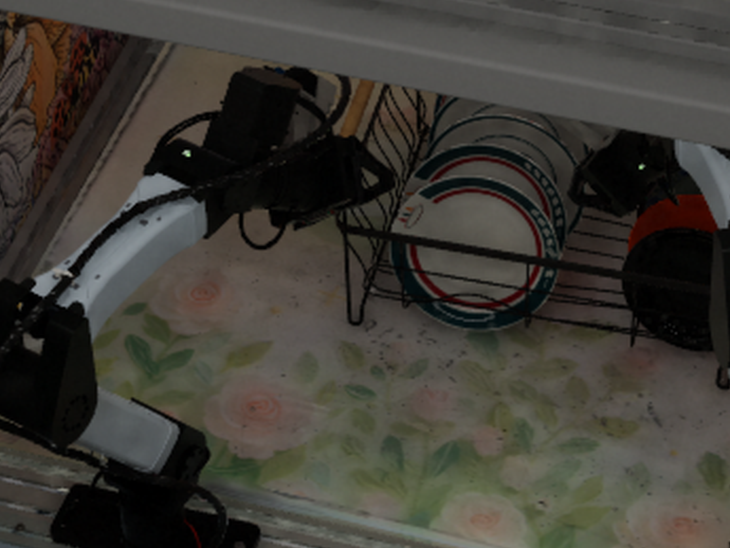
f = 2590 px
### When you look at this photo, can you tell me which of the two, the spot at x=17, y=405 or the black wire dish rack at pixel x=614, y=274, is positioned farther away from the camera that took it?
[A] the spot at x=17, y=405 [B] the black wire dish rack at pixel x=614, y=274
[B]

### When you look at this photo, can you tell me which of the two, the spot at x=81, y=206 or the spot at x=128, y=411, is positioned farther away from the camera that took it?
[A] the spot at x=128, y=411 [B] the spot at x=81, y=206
[B]

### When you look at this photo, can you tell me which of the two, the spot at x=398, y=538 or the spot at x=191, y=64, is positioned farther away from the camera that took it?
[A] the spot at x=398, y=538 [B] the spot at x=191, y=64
[B]

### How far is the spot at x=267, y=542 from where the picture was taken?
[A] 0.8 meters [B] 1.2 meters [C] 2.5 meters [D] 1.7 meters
[C]

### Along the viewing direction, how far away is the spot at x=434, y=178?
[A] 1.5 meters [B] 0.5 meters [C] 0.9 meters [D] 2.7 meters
[D]

